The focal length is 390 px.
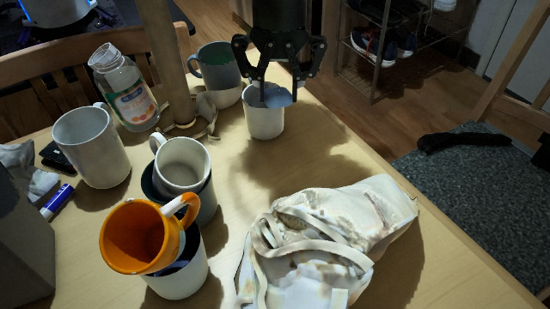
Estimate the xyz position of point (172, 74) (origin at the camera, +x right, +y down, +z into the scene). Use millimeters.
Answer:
(-179, -140, 680)

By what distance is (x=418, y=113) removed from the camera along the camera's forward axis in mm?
1886

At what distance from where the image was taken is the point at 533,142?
173.2 cm

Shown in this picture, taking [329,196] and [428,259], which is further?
[428,259]

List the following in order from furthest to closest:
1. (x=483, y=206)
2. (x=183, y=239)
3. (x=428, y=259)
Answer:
(x=483, y=206)
(x=428, y=259)
(x=183, y=239)

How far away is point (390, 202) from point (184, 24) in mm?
597

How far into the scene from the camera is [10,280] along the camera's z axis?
0.501 m

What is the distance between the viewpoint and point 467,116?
1.860m

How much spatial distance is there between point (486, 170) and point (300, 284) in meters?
0.803

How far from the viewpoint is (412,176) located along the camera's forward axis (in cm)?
104.9

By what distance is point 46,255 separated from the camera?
0.568 m

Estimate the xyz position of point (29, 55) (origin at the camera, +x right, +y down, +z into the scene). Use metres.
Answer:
(-0.509, -0.206, 0.808)

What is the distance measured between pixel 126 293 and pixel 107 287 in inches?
1.25

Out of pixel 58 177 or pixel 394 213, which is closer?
pixel 394 213

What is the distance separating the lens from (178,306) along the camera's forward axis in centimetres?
54.2

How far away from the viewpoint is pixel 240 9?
227.2 centimetres

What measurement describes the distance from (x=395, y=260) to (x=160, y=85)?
0.613 meters
